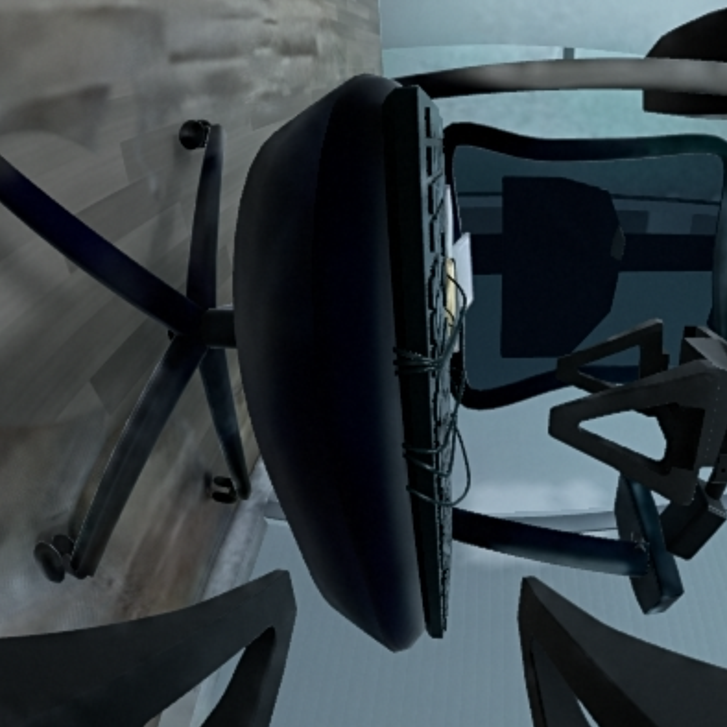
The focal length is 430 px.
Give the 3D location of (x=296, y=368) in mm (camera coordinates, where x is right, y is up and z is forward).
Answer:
(-27, -2, 174)

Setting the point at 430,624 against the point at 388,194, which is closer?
the point at 388,194

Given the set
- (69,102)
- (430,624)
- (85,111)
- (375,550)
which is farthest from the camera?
(85,111)

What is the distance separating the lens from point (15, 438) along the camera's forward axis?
0.389 metres

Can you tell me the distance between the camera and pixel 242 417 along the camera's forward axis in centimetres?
93.6

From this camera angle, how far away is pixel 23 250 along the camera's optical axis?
385 mm

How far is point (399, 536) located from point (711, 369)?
17.8cm

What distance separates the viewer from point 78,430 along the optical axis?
1.609 ft

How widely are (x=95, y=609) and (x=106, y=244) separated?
493 millimetres

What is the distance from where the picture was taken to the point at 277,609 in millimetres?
84

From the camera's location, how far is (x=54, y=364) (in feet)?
1.478

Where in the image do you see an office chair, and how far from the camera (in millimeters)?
[310,334], 161 millimeters

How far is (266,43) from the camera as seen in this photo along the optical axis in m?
0.836

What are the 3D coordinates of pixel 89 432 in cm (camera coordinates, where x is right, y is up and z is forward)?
(-37.9, -10.6, 51.0)

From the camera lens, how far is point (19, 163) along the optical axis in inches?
13.80

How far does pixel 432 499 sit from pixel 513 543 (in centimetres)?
31.1

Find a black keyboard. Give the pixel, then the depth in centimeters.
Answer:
(412,261), 18.6 centimeters

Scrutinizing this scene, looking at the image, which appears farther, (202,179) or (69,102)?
(202,179)

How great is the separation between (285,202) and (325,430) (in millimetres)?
94
